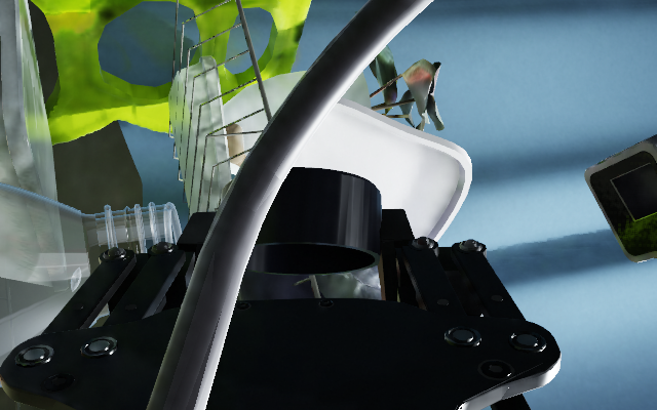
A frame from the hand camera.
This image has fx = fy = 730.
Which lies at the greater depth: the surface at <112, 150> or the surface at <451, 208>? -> The surface at <112, 150>
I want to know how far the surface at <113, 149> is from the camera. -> 101 cm
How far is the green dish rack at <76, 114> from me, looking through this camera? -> 72 cm
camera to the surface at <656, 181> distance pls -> 28 cm
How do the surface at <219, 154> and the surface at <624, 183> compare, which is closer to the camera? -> The surface at <624, 183>
